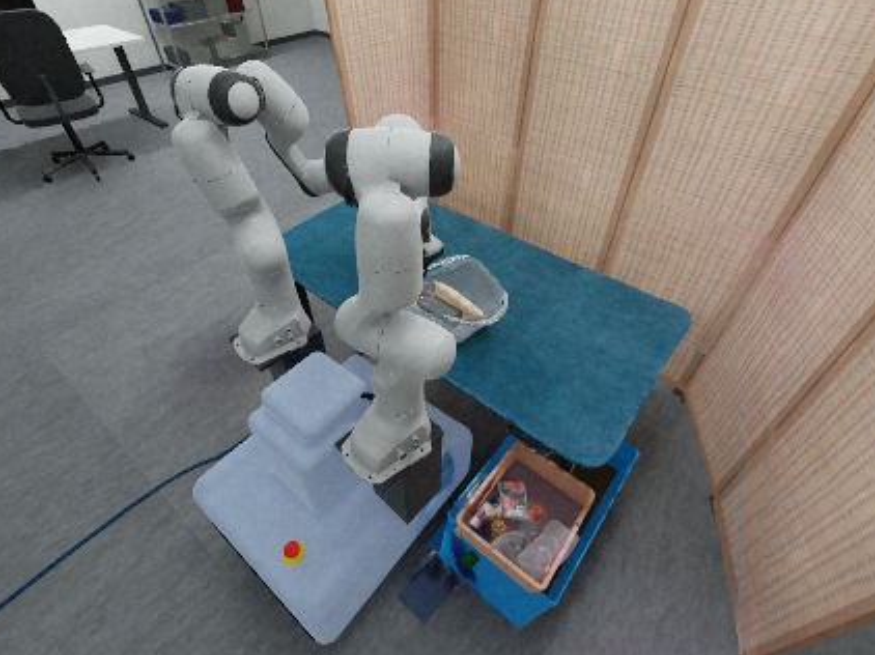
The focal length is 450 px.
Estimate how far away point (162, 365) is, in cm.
215.4
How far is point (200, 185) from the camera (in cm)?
96.5
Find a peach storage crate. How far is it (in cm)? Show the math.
Position in the image: (540, 568)
Opposite edges: (493, 563), (561, 468)
Apparent size = √((561 − 493)² + (563 − 468)²) = 117 px
Actual size ≈ 31.6 cm
Distance = focal length × actual size ÷ apparent size = 450 × 31.6 ÷ 117 = 121.5 cm
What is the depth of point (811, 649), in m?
1.365
